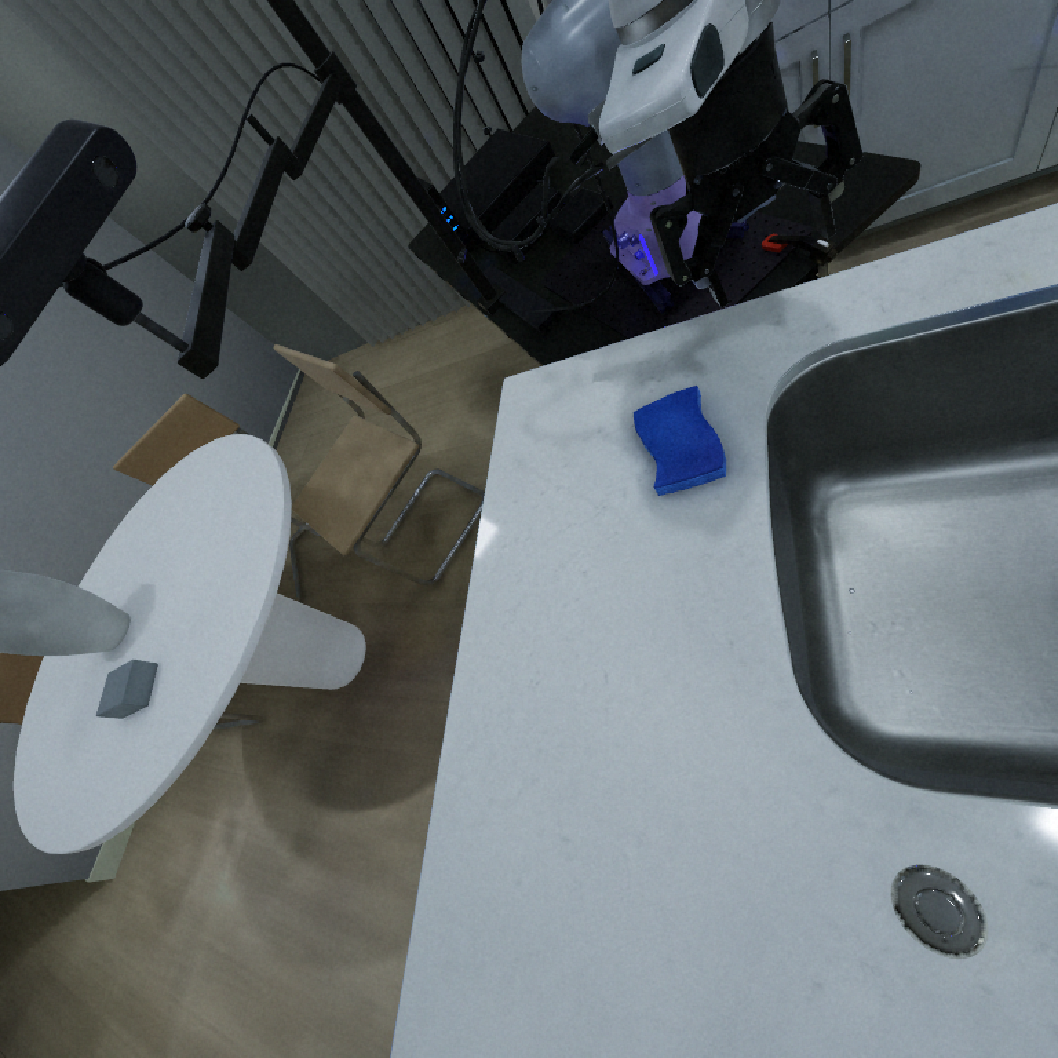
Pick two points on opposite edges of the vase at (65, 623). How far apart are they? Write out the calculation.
True size ~ 19.3 cm
Edge pixels: (65, 583), (65, 655)
Size in the image = 655 - 583 = 72 px
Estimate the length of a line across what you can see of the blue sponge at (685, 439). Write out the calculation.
True size ~ 7.0 cm
Edge pixels: (647, 451), (714, 430)
Size in the image = sqrt((714 - 647)**2 + (451 - 430)**2) = 70 px
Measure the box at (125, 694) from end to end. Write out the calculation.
True size ~ 15.0 cm
Edge pixels: (120, 718), (134, 660)
Size in the image = sqrt((134 - 120)**2 + (718 - 660)**2) = 60 px
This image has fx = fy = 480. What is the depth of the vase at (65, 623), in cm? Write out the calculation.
Distance from the camera = focal length * true size / size in the image = 480 * 19.3 / 72 = 128.7 cm
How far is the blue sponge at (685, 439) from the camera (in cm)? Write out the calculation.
Distance from the camera = focal length * true size / size in the image = 480 * 7.0 / 70 = 48.0 cm
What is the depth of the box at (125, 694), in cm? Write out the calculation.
Distance from the camera = focal length * true size / size in the image = 480 * 15.0 / 60 = 120.0 cm
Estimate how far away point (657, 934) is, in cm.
36.7
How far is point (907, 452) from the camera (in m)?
0.609
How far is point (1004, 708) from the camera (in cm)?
49.1
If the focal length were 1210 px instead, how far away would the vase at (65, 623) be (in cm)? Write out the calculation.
Distance from the camera = focal length * true size / size in the image = 1210 * 19.3 / 72 = 324.3 cm
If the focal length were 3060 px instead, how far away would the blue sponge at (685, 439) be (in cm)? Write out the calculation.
Distance from the camera = focal length * true size / size in the image = 3060 * 7.0 / 70 = 306.0 cm
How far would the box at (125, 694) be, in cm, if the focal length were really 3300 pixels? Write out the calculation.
Distance from the camera = focal length * true size / size in the image = 3300 * 15.0 / 60 = 825.0 cm
